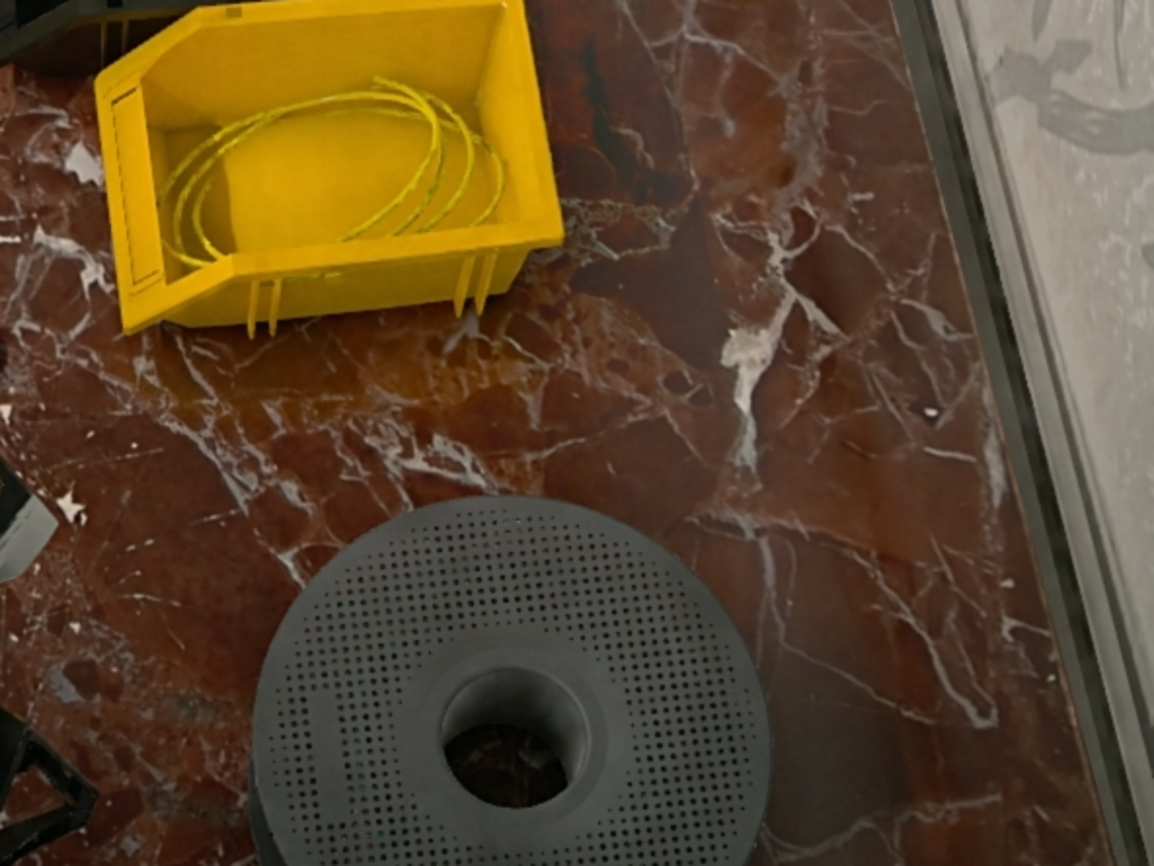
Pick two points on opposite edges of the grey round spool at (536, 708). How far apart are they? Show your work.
Physical size: about 19.7 cm
Endpoints: (253, 708), (768, 708)
Size in pixels = 768 - 253 = 515 px
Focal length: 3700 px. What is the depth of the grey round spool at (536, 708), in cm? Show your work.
Distance = focal length * physical size / size in pixels = 3700 * 19.7 / 515 = 141.5 cm
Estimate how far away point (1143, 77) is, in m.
1.480
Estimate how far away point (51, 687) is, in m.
1.475
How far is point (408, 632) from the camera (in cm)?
142.4
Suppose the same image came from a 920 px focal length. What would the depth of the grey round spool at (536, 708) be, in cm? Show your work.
Distance = focal length * physical size / size in pixels = 920 * 19.7 / 515 = 35.2 cm
